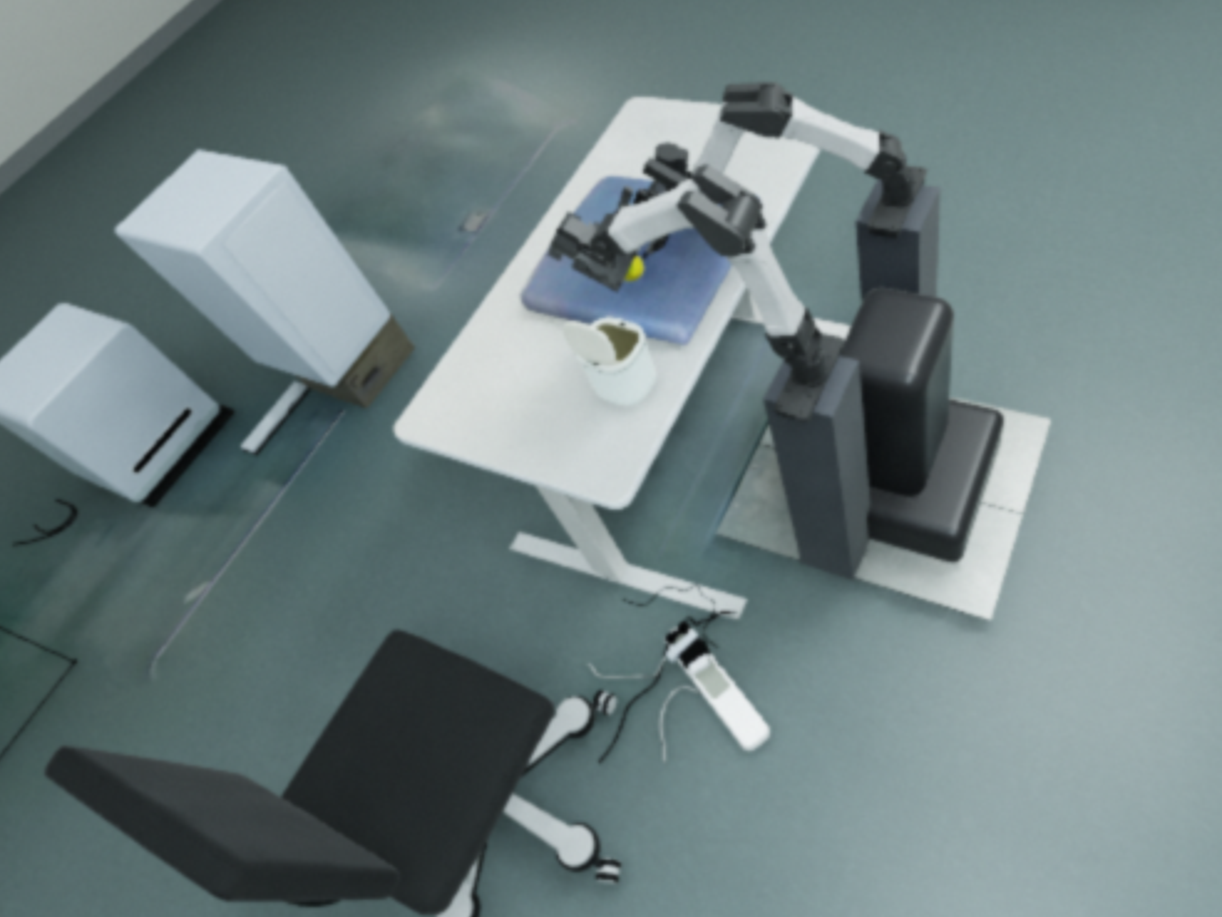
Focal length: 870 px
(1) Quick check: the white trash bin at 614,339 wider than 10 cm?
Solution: yes
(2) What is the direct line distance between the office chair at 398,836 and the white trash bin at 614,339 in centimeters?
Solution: about 104 cm
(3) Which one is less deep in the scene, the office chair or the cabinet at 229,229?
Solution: the office chair
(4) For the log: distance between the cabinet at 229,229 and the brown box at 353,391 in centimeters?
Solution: about 68 cm
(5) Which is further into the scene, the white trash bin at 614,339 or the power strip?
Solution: the power strip
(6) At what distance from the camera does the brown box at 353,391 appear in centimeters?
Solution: about 286 cm
